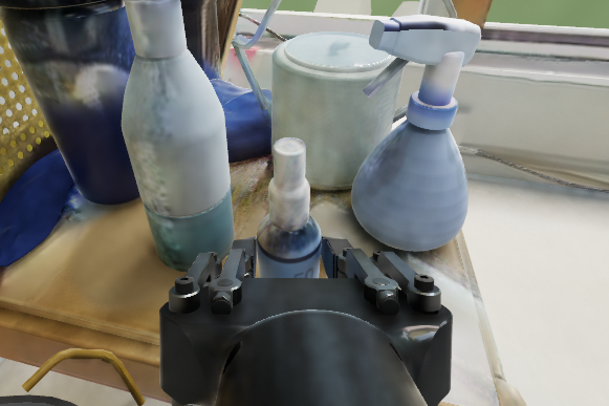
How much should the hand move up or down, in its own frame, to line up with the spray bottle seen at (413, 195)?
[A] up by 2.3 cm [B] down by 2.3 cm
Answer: [A]
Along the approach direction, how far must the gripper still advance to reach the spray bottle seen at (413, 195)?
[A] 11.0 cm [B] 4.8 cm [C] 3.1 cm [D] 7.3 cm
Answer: [C]
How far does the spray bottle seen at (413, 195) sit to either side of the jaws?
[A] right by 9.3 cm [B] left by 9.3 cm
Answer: [A]
